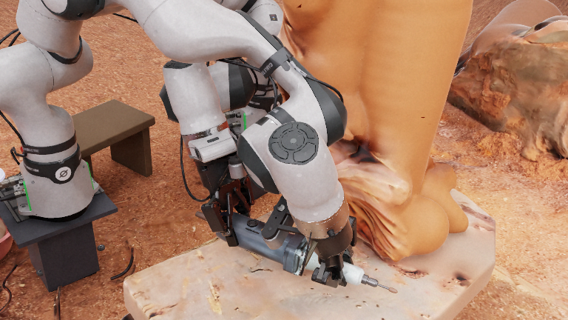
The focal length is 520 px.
Please report the distance between the lens and the brown stool near (120,135).
Options: 160.2 centimetres | 445.9 centimetres | 267.2 centimetres
160.2 centimetres
How far is pixel (180,3) from me, looking through this camera?
Options: 43.5 centimetres | 74.9 centimetres
74.9 centimetres
Camera distance of pixel (26,19)?
Options: 25.0 centimetres | 92.1 centimetres | 176.6 centimetres | 48.0 centimetres
92.1 centimetres
i need the depth for pixel (124,163)
Options: 182.5 centimetres | 371.7 centimetres
182.5 centimetres
